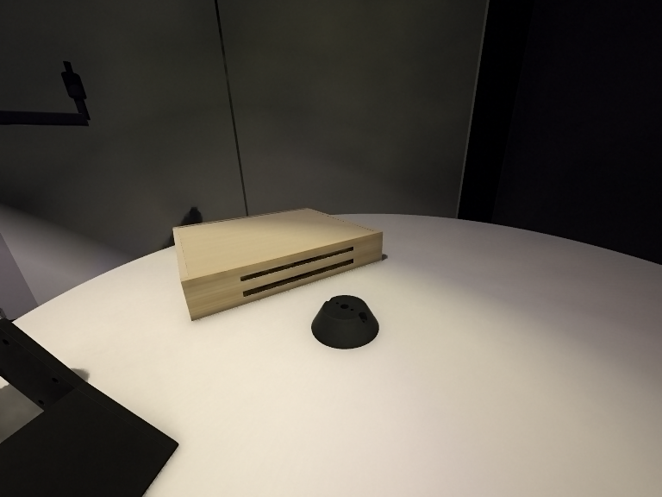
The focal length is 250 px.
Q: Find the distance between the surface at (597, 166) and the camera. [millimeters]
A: The camera is 726mm from the surface at (597, 166).
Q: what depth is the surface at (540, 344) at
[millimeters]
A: About 236mm.
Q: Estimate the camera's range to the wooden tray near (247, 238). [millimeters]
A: The wooden tray near (247, 238) sits about 409mm away.
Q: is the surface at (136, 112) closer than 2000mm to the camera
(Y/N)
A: Y.
